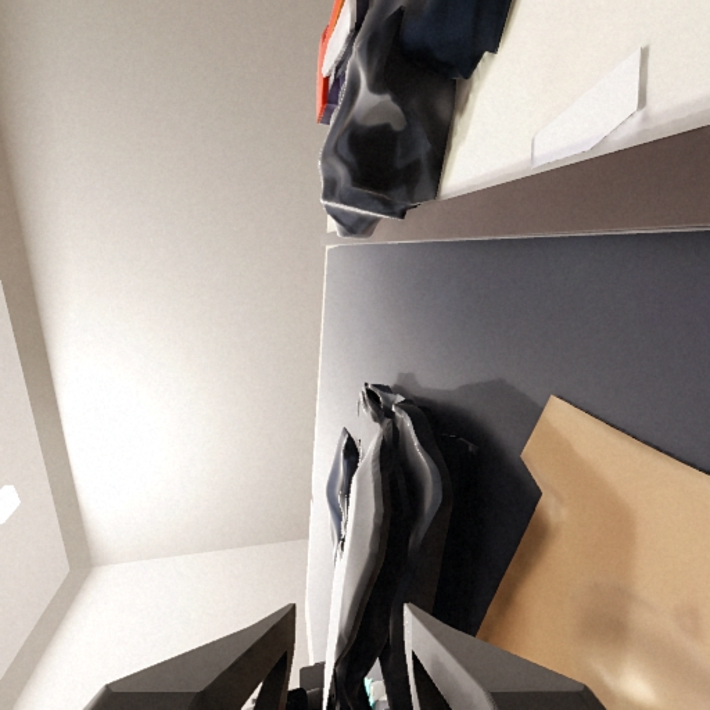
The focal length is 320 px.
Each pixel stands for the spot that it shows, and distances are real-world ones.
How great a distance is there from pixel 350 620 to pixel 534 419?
0.735ft

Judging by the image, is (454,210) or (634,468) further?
(454,210)

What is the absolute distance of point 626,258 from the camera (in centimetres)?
15.7

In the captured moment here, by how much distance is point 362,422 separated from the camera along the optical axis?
43.0 cm

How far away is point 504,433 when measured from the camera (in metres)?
0.238

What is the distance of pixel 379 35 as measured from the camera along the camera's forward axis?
0.291 metres

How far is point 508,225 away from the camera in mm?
221

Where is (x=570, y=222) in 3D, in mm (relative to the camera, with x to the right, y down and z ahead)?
(118, -73, 175)

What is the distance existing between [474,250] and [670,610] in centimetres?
24.5

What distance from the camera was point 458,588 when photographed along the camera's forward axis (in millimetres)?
282

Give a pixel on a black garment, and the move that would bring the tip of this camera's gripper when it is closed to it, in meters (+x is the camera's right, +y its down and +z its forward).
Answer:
(405, 139), offset (0.054, -0.320, 0.213)

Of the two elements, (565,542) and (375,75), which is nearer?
(565,542)

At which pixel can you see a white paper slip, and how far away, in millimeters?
(623, 94), 158 millimeters

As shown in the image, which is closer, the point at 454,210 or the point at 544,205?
the point at 544,205

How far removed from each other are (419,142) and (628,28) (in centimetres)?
18.5

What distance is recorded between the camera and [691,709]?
13.0 cm

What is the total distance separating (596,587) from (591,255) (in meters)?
0.176

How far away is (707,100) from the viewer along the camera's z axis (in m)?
0.129

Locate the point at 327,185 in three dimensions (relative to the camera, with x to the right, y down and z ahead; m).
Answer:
(-0.033, -0.207, 0.388)

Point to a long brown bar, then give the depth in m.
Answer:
[653,176], 0.137 m
